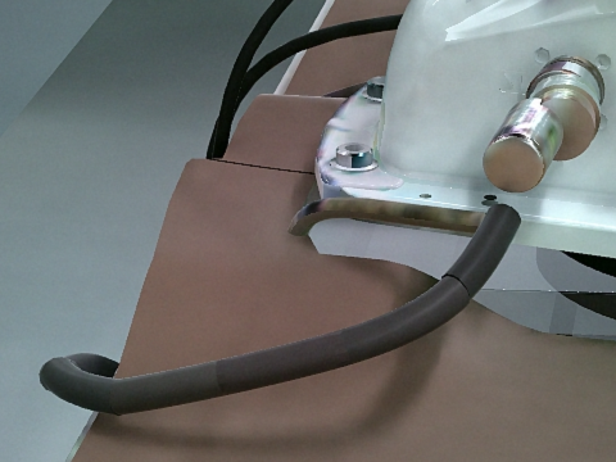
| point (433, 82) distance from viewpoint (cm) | 84.1 |
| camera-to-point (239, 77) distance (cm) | 93.7 |
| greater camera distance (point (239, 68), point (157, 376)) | point (239, 68) |
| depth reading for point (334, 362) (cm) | 73.7 |
